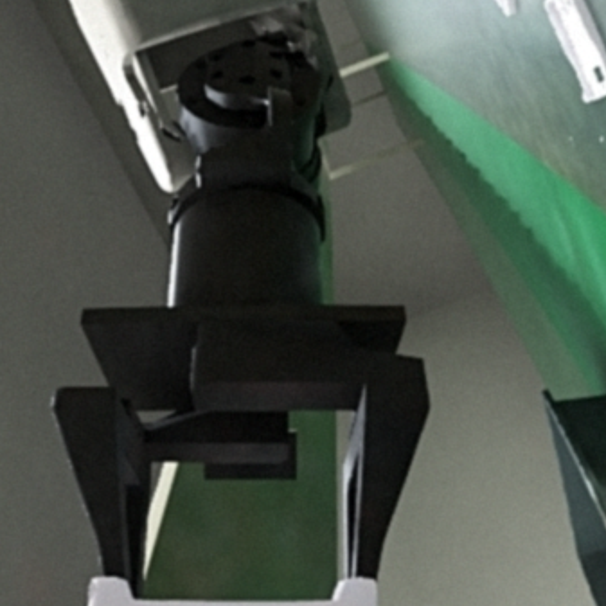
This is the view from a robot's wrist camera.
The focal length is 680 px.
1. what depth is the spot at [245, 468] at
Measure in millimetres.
Roughly 298 mm.
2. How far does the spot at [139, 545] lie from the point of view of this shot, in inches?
Roughly 8.2 in.
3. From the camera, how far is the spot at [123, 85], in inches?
Roughly 11.3 in.
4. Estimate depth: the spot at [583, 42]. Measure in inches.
Roughly 18.5 in.
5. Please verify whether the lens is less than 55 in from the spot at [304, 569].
Yes.
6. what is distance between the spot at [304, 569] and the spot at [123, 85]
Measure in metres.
Roughly 0.617 m.
